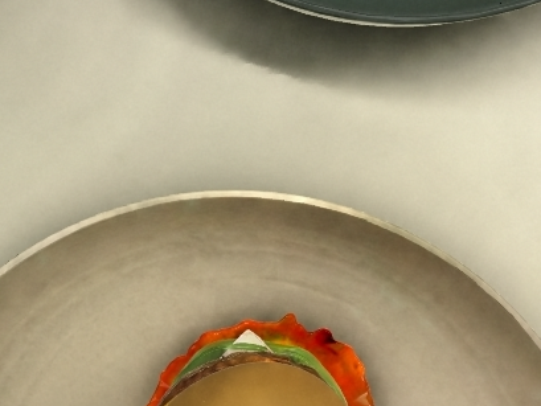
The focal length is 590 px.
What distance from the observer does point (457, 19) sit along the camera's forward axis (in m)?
0.189

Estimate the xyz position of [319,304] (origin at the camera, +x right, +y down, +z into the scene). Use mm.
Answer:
(18, 38, 222)

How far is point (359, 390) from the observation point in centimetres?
20.7

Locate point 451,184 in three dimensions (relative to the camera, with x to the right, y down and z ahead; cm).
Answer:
(6.9, -0.7, 22.6)

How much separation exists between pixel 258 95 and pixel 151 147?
0.046 metres

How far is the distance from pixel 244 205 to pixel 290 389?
62 mm

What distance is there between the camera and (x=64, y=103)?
0.226 m

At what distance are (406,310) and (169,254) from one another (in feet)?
0.294

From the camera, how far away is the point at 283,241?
21.5 cm

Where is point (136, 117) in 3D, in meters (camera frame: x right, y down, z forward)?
(-0.051, -0.033, 0.226)

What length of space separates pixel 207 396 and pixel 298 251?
0.068 metres

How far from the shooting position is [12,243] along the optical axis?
22.6 centimetres

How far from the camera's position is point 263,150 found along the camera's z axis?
0.742ft

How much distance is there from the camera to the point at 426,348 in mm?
221

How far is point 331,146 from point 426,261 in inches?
2.27

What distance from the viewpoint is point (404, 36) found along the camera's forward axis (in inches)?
8.90

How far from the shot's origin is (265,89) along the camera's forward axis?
226 millimetres
